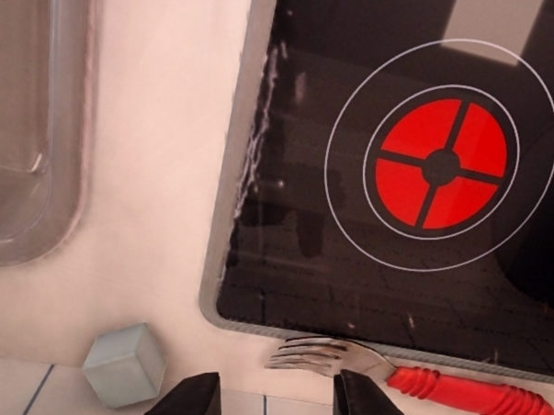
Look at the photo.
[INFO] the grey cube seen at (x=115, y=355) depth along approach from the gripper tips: 4.2 centimetres
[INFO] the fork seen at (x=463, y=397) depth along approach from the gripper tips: 6.9 centimetres
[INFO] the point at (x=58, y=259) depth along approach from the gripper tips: 5.3 centimetres
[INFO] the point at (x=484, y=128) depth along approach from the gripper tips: 4.3 centimetres
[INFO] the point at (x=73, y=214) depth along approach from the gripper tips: 4.3 centimetres
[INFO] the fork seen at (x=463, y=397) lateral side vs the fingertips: right
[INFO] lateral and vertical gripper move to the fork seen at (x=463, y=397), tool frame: right: 8.7 centimetres; down: 3.3 centimetres
